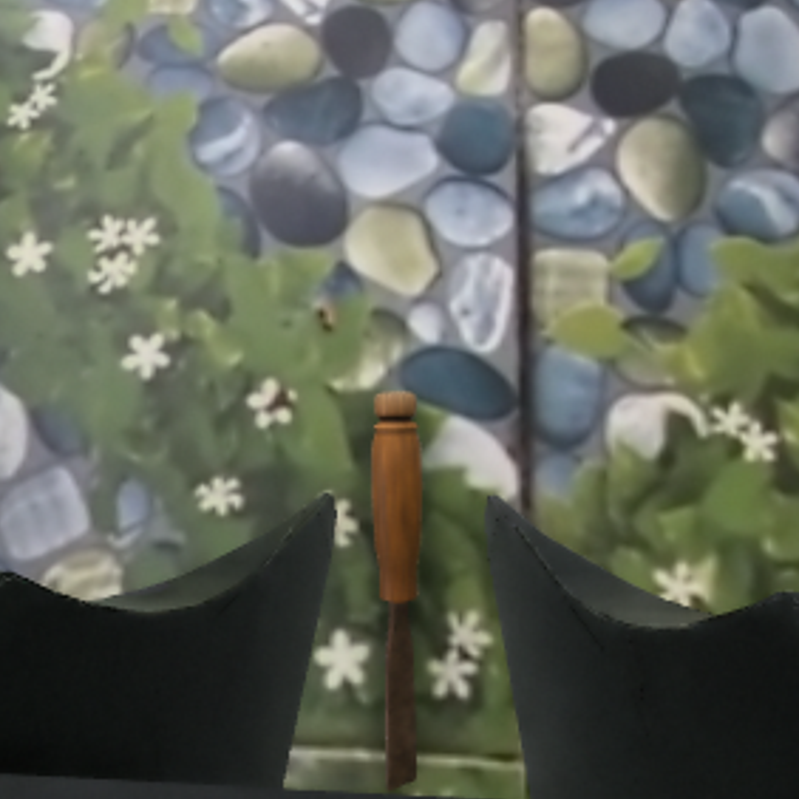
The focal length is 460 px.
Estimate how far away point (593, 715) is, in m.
0.062
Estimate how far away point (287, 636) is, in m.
0.100
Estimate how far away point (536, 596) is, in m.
0.088
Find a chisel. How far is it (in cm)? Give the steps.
Position in the image: (386, 491)
Edge pixels: (396, 391), (396, 787)
Apparent size = 787 - 391 = 396 px
Real size: about 15.4 cm
Depth = focal length * real size / apparent size = 460 * 15.4 / 396 = 17.9 cm
